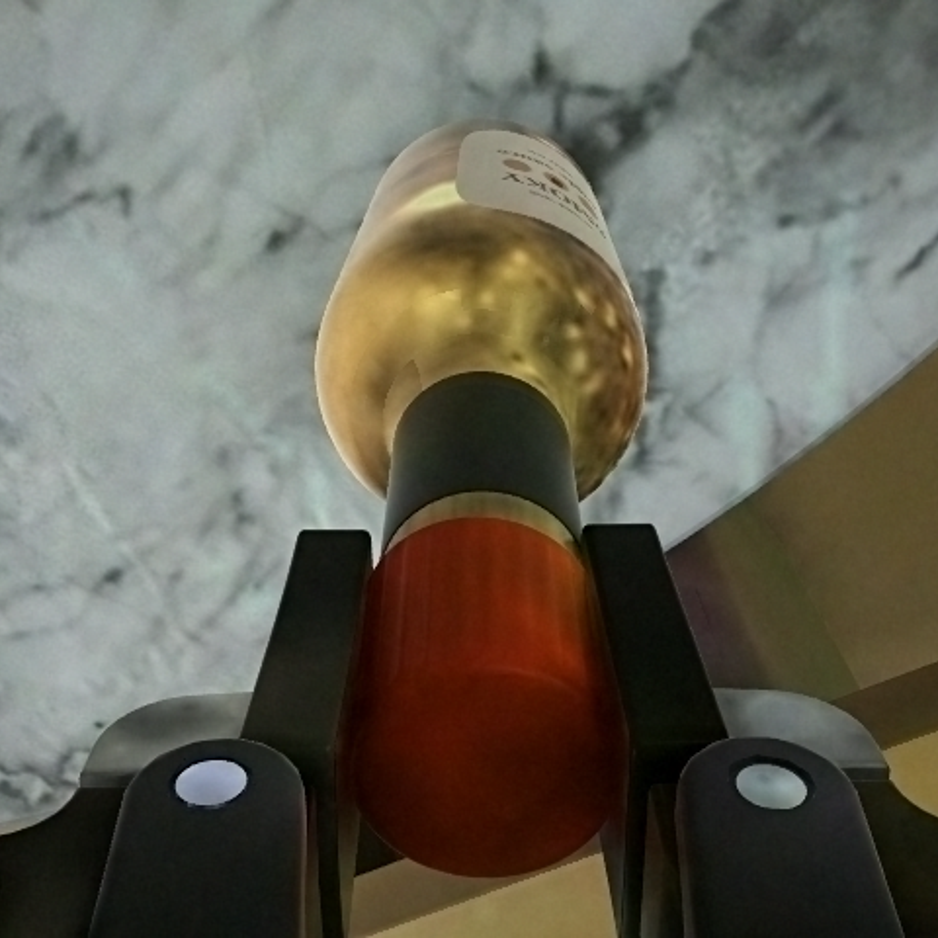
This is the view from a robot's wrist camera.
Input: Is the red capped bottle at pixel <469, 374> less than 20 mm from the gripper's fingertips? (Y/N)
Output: N
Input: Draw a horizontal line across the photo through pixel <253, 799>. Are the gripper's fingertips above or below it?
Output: above
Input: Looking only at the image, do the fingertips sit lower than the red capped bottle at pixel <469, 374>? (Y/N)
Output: Y
